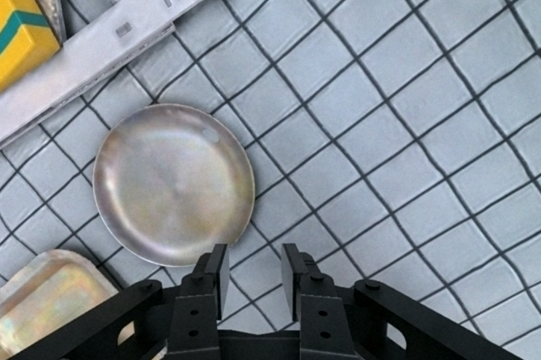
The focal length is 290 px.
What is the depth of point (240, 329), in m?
0.272
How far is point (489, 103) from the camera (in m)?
0.207
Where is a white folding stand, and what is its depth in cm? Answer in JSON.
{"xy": [125, 36], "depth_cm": 21.3}
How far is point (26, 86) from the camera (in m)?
0.232
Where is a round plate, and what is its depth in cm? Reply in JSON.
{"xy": [183, 206], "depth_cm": 25.1}
